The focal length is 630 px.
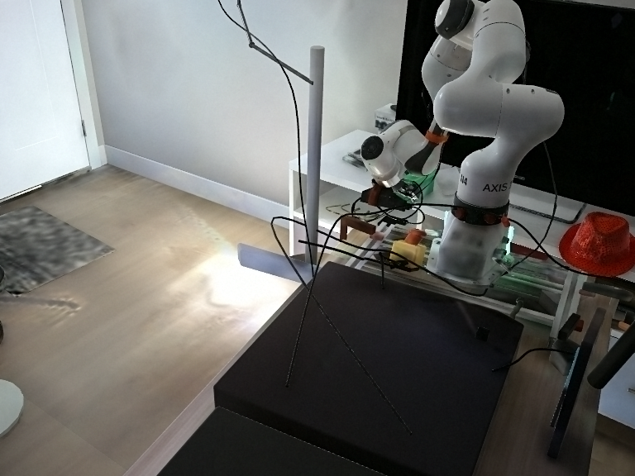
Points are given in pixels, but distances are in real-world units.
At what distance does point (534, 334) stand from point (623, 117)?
885 mm

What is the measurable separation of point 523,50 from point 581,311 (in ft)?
1.874

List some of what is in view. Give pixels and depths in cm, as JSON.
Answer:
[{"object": "red sequined hat", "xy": [608, 256], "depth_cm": 172.1}, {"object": "thin dark panel", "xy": [565, 412], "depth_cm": 97.4}]

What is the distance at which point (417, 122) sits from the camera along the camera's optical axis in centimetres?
224.6

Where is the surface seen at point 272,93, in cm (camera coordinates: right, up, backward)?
(-20.4, 65.5, -287.7)

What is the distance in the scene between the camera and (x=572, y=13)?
5.962 feet

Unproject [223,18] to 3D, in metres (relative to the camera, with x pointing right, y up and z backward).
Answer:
(-0.424, 0.992, -2.866)

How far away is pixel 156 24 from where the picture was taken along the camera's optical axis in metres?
3.131

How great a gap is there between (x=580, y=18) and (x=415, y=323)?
1.142m

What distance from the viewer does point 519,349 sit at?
1.262m

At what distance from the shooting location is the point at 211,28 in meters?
2.934

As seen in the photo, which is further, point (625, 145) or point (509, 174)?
point (625, 145)

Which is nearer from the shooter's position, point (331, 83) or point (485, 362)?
point (485, 362)

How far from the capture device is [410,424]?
38.87 inches

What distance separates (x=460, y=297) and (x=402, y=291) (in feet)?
0.463

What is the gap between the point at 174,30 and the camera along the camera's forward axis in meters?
3.077

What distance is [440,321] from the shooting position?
3.980 feet

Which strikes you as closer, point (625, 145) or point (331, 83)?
point (625, 145)
